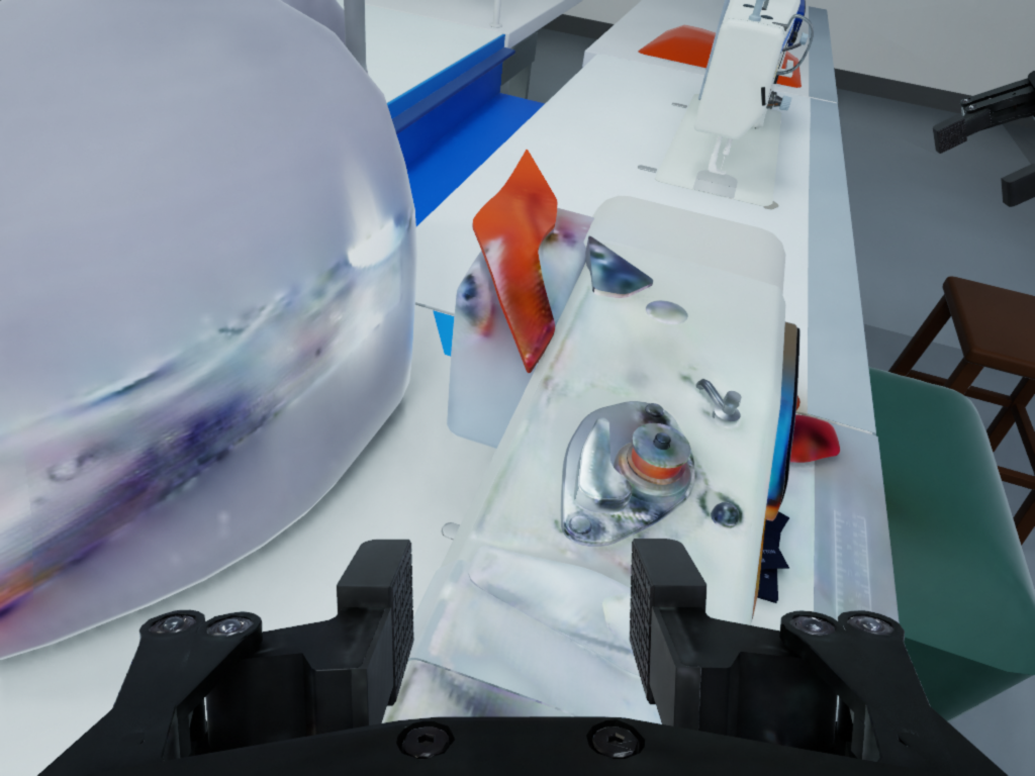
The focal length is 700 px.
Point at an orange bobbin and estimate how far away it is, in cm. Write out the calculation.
Location: (663, 461)
Edges: (631, 445), (685, 463)
Span in pixels = √((685 − 631)² + (463 − 445)²) = 57 px
True span ≈ 1.9 cm
Distance from the camera = focal length × true span / span in pixels = 700 × 1.9 / 57 = 23.3 cm
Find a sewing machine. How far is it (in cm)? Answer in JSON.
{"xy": [743, 71], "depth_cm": 96.3}
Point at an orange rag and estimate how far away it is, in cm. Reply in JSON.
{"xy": [519, 234], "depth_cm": 37.7}
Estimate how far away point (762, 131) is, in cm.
128.9
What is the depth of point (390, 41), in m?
1.473
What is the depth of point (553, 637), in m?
0.203
